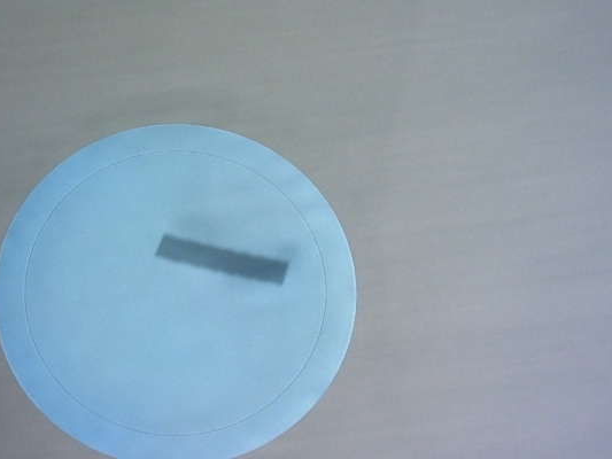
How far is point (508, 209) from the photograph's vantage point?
444 millimetres

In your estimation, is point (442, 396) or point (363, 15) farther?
point (363, 15)

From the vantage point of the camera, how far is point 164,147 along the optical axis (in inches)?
17.49

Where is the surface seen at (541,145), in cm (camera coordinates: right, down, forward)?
(4.9, -1.8, 45.0)

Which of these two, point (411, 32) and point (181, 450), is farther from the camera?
point (411, 32)

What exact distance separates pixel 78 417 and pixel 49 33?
84mm

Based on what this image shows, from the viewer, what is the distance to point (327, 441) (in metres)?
0.425

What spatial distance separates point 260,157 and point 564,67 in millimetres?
69

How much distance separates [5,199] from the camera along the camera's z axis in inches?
17.29

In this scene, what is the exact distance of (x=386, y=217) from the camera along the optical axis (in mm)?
442

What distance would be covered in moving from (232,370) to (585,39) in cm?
10.6

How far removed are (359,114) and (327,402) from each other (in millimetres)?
63

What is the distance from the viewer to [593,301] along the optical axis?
0.438 m

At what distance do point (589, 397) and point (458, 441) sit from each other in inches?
1.12

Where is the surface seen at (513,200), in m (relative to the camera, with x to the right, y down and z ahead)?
(0.043, -0.006, 0.445)

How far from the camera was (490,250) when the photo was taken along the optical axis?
441 millimetres

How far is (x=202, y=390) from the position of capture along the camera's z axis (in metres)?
0.427

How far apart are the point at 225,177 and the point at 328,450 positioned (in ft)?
0.201

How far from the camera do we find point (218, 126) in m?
0.447

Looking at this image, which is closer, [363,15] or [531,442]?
[531,442]

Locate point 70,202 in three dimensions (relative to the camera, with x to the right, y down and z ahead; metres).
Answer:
(-0.048, -0.006, 0.439)
